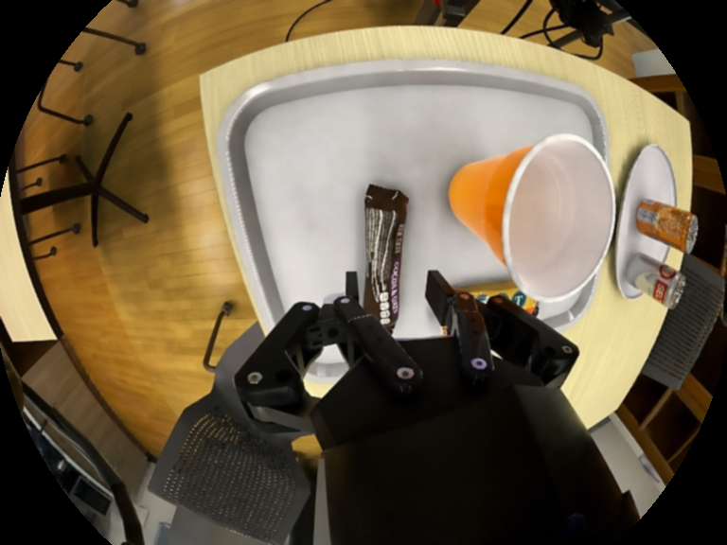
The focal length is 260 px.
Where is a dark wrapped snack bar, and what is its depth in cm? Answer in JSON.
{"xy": [386, 251], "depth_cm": 20.1}
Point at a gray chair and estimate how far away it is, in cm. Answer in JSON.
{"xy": [230, 402], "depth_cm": 65.8}
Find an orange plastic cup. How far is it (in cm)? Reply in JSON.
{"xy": [531, 224], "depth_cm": 17.2}
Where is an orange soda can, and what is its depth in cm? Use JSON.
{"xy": [647, 226], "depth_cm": 19.9}
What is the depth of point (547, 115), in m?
0.178
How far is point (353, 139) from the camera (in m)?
0.189
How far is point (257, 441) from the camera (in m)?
0.639
